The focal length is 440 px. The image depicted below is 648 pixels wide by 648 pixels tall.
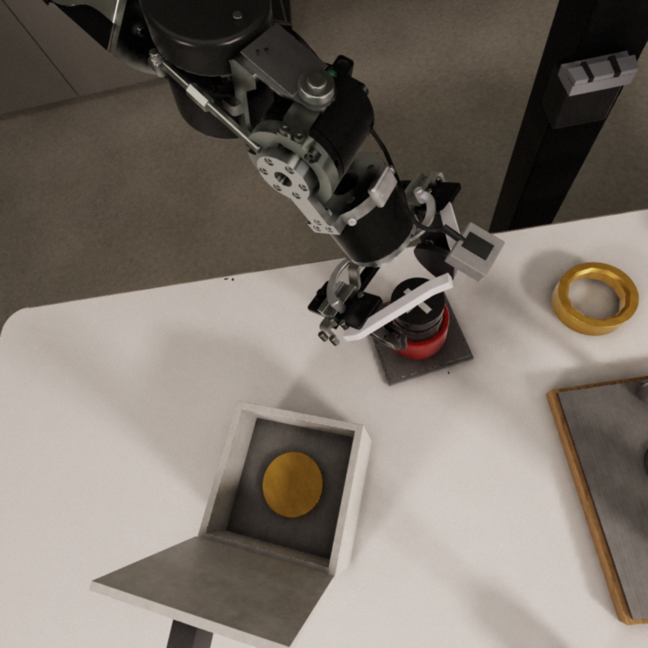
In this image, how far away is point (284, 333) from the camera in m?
0.50

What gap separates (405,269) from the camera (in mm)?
504

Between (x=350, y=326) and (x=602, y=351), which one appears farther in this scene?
(x=602, y=351)

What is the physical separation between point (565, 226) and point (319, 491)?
38.7 cm

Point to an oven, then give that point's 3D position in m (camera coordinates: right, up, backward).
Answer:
(223, 575), at (-0.063, -0.158, -0.276)

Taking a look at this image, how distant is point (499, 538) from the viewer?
0.39 m

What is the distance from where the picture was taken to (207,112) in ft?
0.89

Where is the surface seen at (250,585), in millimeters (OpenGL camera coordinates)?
(-45, -160, -269)

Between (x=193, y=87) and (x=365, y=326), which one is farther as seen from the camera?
(x=365, y=326)

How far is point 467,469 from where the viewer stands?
1.349ft

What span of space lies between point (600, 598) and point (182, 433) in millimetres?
409

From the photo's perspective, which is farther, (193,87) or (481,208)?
(481,208)

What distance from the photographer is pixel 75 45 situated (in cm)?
168.4

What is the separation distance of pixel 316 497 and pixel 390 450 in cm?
9.3

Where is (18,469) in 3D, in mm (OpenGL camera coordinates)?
(-342, -162, -493)

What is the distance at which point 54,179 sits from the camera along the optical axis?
177.1 cm

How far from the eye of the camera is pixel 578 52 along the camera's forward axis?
14.78 inches

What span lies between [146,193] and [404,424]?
1.54 m

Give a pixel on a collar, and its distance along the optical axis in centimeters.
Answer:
(607, 273), 43.8 centimeters
